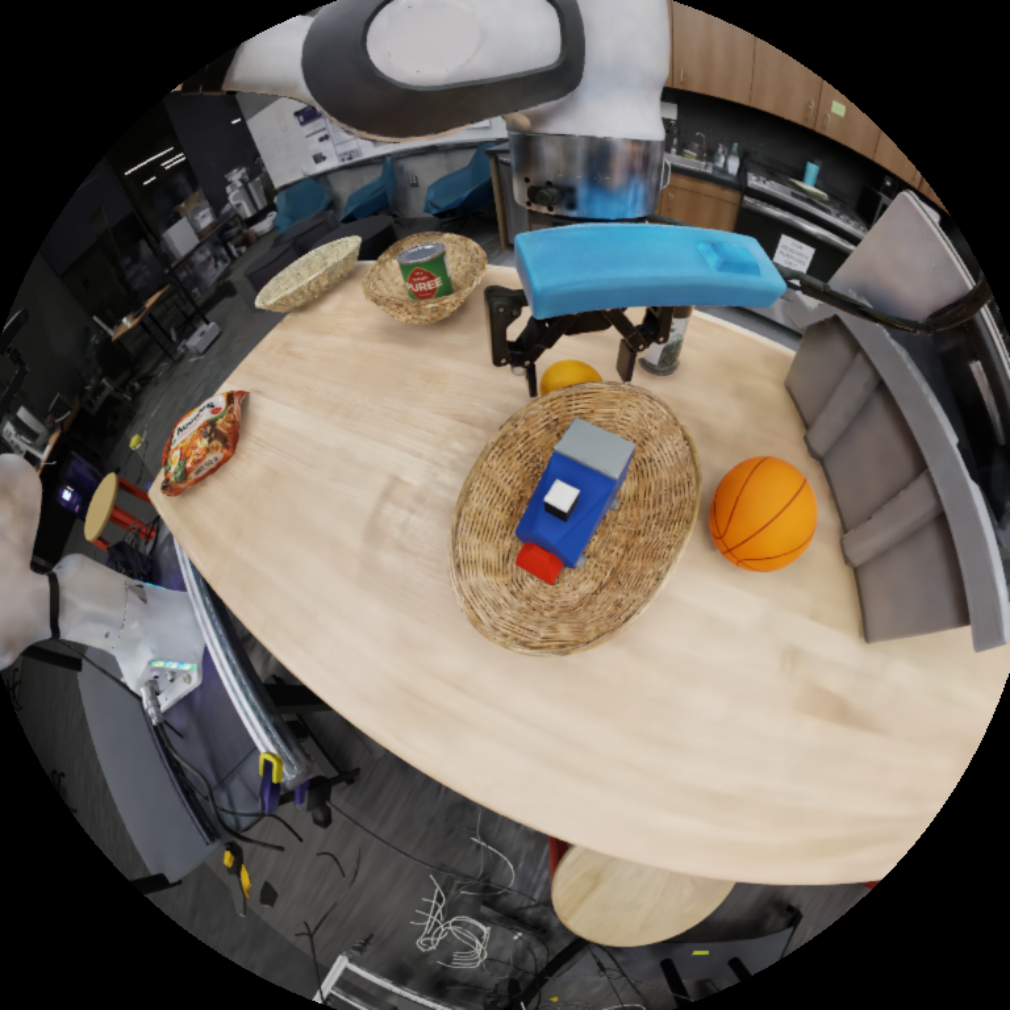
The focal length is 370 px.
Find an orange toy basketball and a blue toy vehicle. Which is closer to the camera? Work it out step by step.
Orange toy basketball: pixel (758, 489), depth: about 20.7 cm
Blue toy vehicle: pixel (570, 472), depth: about 24.2 cm
Depths: 20.7 < 24.2
Closer to the camera: orange toy basketball
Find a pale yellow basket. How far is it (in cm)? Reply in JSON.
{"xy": [305, 291], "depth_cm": 49.8}
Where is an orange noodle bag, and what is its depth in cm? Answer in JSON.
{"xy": [187, 451], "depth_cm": 35.6}
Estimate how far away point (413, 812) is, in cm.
95.4
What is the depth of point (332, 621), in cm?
28.2
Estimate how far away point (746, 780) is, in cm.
18.2
